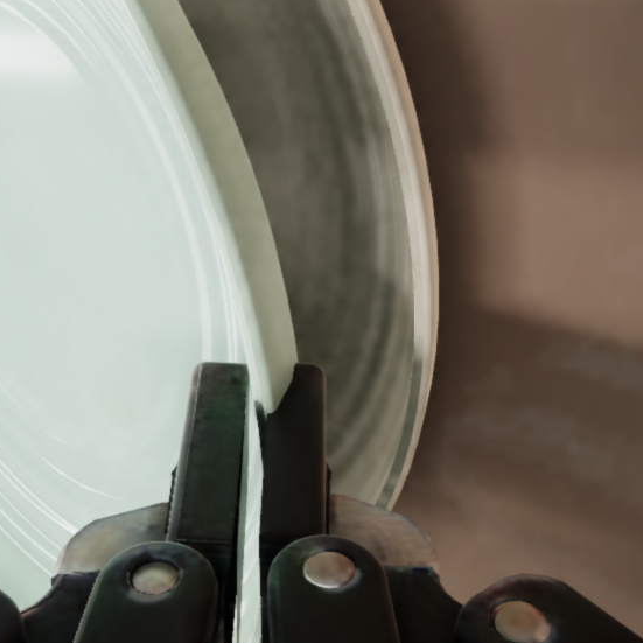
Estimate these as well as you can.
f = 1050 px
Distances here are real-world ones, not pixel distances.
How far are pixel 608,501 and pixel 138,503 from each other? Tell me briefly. Roughly 95mm.
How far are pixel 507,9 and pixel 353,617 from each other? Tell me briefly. Roughly 99mm.
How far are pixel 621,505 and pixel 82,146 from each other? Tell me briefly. Roughly 114mm.
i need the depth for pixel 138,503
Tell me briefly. Approximately 220mm.
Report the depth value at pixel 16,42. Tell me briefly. Looks like 189mm.
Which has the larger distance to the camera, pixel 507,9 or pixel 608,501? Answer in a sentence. That's pixel 608,501.
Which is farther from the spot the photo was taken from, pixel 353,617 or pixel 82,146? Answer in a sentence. Pixel 82,146 is further.
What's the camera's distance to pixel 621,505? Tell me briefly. Depth: 182mm.
